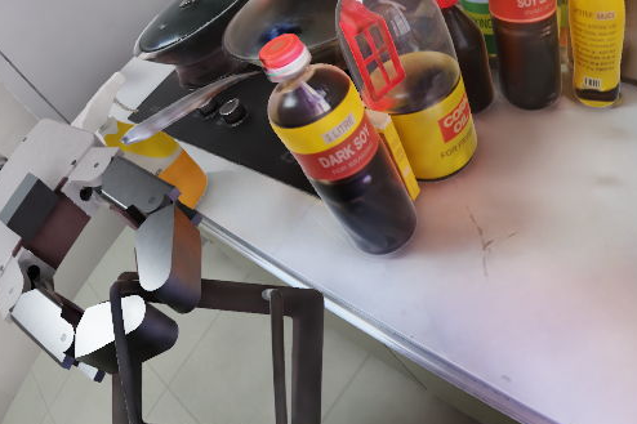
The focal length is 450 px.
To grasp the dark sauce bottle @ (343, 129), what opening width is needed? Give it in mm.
75

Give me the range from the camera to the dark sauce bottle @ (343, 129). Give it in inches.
13.7

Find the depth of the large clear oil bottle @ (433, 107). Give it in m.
0.432

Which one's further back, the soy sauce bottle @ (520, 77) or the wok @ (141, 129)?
soy sauce bottle

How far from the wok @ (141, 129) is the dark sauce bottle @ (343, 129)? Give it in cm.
25.3

